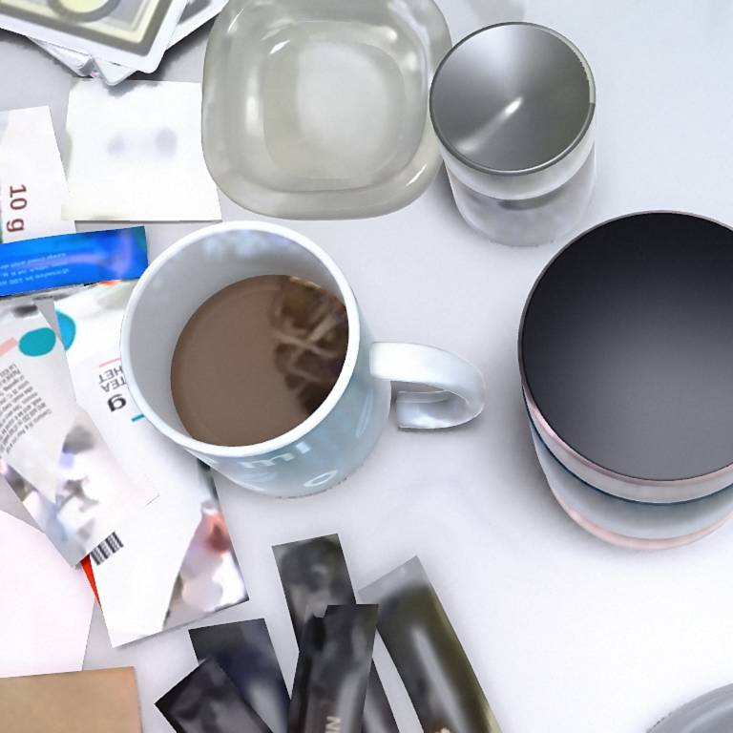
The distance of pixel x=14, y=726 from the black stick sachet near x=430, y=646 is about 6.2 inches.
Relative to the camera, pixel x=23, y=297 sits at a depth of 24.7 inches.
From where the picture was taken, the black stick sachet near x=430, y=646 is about 22.2 inches away.
